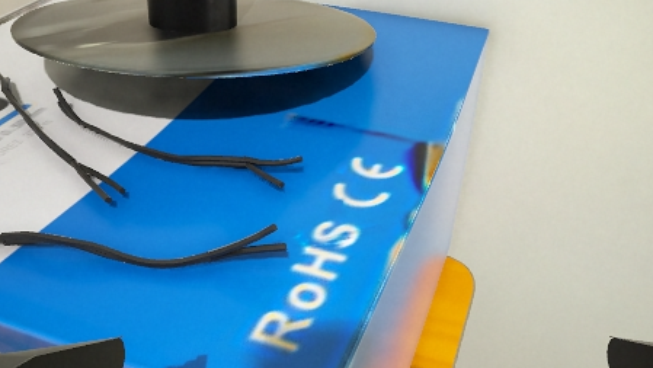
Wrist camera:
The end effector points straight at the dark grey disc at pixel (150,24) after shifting 135 millimeters to the left and 137 millimeters up.
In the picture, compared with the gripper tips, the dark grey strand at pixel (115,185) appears higher.
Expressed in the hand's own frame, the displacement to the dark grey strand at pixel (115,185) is 123 millimeters to the left, 33 millimeters up and 158 millimeters forward.
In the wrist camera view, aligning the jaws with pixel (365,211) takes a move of 5 millimeters to the right and 20 millimeters up.
